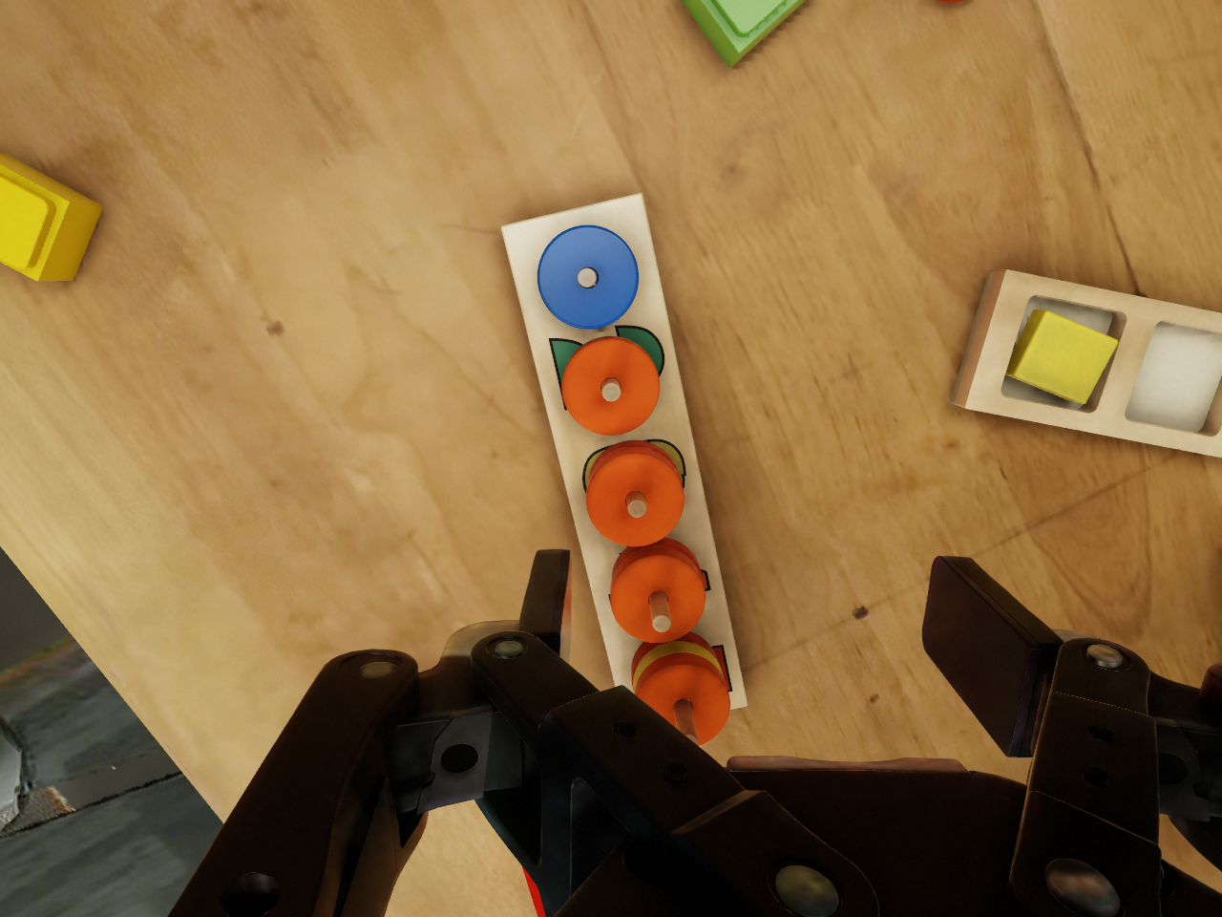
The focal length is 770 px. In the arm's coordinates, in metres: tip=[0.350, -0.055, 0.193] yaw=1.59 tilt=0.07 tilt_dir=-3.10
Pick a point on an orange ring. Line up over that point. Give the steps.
Orange ring: at (651, 466)
Where the gripper would land: (677, 444)
Error right in the image: about -0.012 m
Error up in the image: about -0.004 m
Image right, in the arm's axes = (cos(yaw), sin(yaw)) = (cos(1.59), sin(1.59)) = (-0.019, 1.000)
Image up, in the arm's axes = (-sin(yaw), cos(yaw)) = (-1.000, -0.019)
Move = error right * image right + error up * image up = -0.012 * (-0.019, 1.000) + (-0.004) * (-1.000, -0.019) = (0.004, -0.012) m
Target = tip + move = (0.350, -0.055) + (0.004, -0.012) = (0.354, -0.067) m
Distance to move = sqrt(0.004^2 + (-0.012)^2) = 0.013 m
Lined up before moving (within 0.02 m)? 0.013 < 0.02, so yes
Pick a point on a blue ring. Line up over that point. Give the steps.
Blue ring: at (590, 242)
Where the gripper would land: (677, 444)
Error right in the image: about -0.036 m
Error up in the image: about 0.075 m
Image right, in the arm's axes = (cos(yaw), sin(yaw)) = (cos(1.59), sin(1.59)) = (-0.019, 1.000)
Image up, in the arm's axes = (-sin(yaw), cos(yaw)) = (-1.000, -0.019)
Move = error right * image right + error up * image up = -0.036 * (-0.019, 1.000) + 0.075 * (-1.000, -0.019) = (-0.074, -0.037) m
Target = tip + move = (0.350, -0.055) + (-0.074, -0.037) = (0.276, -0.092) m
Distance to move = sqrt((-0.074)^2 + (-0.037)^2) = 0.083 m
Lined up before moving (within 0.02 m)? 0.083 >= 0.02, so no
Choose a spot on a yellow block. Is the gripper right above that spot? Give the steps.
Yellow block: at (1066, 364)
Where the gripper would land: (677, 444)
Error right in the image: about 0.147 m
Error up in the image: about 0.033 m
Image right, in the arm's axes = (cos(yaw), sin(yaw)) = (cos(1.59), sin(1.59)) = (-0.019, 1.000)
Image up, in the arm's axes = (-sin(yaw), cos(yaw)) = (-1.000, -0.019)
Move = error right * image right + error up * image up = 0.147 * (-0.019, 1.000) + 0.033 * (-1.000, -0.019) = (-0.036, 0.146) m
Target = tip + move = (0.350, -0.055) + (-0.036, 0.146) = (0.314, 0.091) m
Distance to move = sqrt((-0.036)^2 + 0.146^2) = 0.150 m
Lined up (within 0.02 m)? 0.150 >= 0.02, so no
